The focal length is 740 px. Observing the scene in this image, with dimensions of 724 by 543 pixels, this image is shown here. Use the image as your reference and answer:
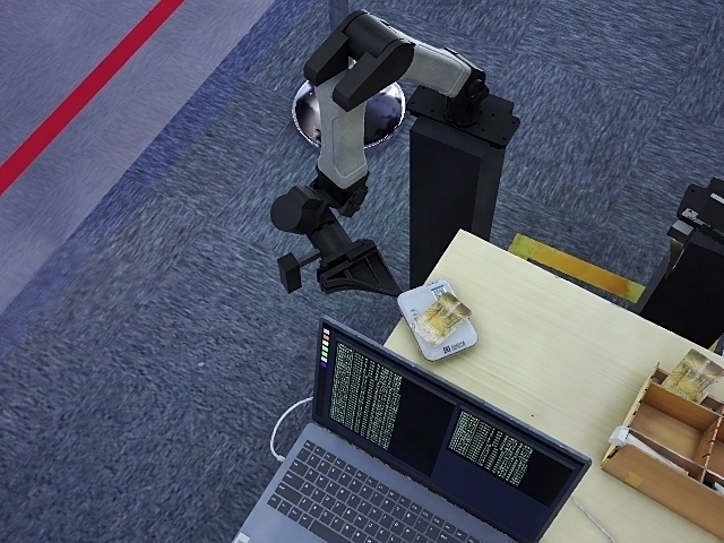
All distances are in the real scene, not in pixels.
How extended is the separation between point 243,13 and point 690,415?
207.6 centimetres

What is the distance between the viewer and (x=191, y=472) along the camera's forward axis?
1803mm

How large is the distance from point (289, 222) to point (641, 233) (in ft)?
4.202

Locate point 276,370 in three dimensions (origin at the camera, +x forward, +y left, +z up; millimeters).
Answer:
(1918, 221, -257)

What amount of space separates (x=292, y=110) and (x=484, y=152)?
1.138 m

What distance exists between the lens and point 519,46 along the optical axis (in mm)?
2410

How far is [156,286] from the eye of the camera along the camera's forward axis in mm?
2058

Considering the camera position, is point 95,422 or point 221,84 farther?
point 221,84

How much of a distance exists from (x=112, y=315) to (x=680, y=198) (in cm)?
162.0

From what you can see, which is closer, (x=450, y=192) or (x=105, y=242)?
(x=450, y=192)

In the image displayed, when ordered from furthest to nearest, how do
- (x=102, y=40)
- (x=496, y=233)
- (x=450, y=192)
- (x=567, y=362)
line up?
(x=102, y=40) > (x=496, y=233) > (x=450, y=192) > (x=567, y=362)

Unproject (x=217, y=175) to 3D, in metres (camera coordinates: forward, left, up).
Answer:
(2.229, 0.434, 0.288)

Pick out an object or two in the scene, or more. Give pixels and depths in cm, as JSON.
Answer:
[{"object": "grey card reader", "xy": [454, 342], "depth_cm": 111.3}, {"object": "grey laptop", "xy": [429, 446], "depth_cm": 95.8}]

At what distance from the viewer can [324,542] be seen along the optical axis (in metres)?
0.997

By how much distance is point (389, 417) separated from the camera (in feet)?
3.170

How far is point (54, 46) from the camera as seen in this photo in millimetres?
2531

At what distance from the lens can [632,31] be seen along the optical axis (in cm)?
241.5

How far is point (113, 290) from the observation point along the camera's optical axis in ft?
6.759
